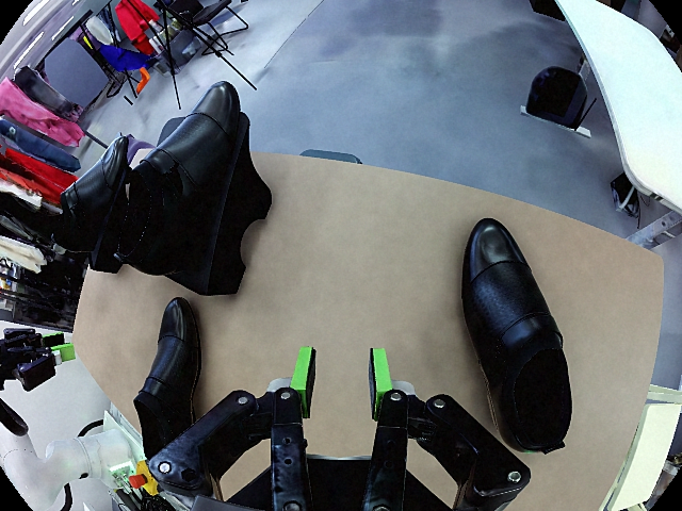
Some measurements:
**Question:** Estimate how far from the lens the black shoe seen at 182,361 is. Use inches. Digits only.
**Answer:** 12.8

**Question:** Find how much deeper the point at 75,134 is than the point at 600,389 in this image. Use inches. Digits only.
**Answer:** 30.7

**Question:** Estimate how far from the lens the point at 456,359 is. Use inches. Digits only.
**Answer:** 11.4

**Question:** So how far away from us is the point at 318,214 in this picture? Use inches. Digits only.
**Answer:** 15.2

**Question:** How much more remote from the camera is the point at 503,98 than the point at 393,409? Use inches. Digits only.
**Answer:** 48.4

